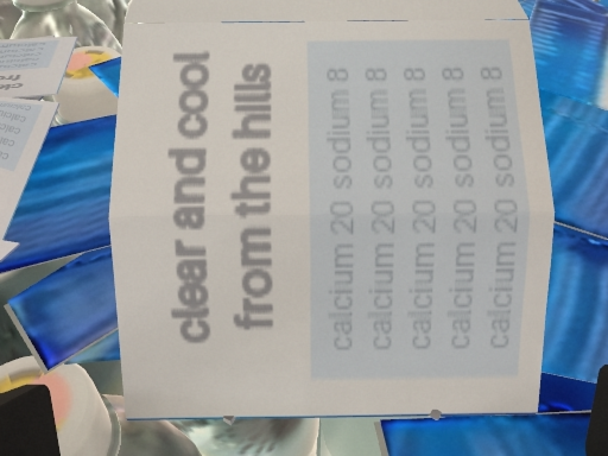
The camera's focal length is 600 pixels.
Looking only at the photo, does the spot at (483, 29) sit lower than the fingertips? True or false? false
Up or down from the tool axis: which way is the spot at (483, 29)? up
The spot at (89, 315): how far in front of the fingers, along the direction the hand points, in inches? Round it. 2
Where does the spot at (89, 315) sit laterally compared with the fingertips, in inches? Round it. left: 2
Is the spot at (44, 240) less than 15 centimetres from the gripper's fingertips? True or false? true
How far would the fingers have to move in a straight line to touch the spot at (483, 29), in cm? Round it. 6
